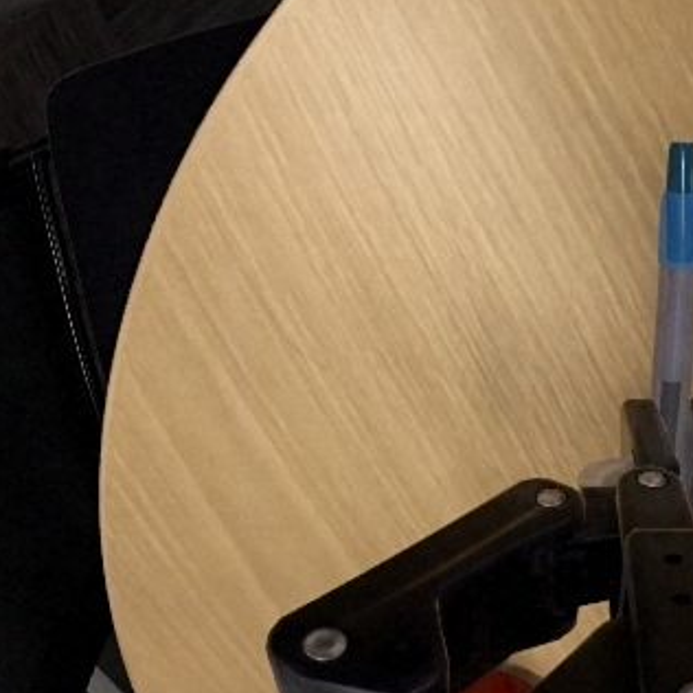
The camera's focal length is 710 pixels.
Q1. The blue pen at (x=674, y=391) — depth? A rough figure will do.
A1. Approx. 6 inches.

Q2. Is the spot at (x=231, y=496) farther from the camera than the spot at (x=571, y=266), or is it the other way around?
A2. The spot at (x=231, y=496).

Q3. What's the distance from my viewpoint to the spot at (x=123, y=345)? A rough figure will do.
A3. Approx. 10 inches.

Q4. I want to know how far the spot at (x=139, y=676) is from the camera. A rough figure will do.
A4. Approx. 12 inches.

